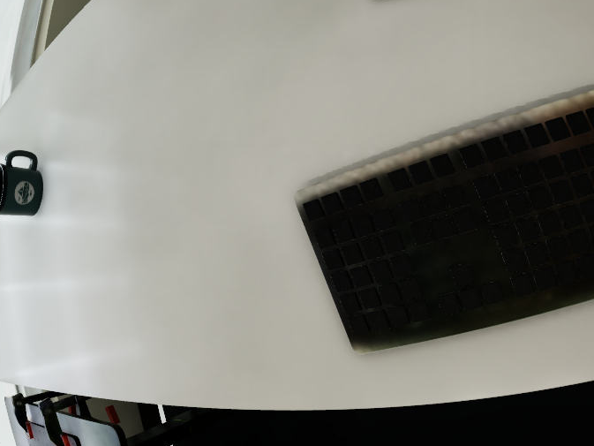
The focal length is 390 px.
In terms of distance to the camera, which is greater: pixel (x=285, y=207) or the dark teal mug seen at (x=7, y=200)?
The more distant is the dark teal mug seen at (x=7, y=200).
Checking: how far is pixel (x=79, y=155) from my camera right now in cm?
Roughly 62.4 cm.
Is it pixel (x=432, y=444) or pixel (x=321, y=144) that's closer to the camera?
Pixel (x=321, y=144) is the nearer one.
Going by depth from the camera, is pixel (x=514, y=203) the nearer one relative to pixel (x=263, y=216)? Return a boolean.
True
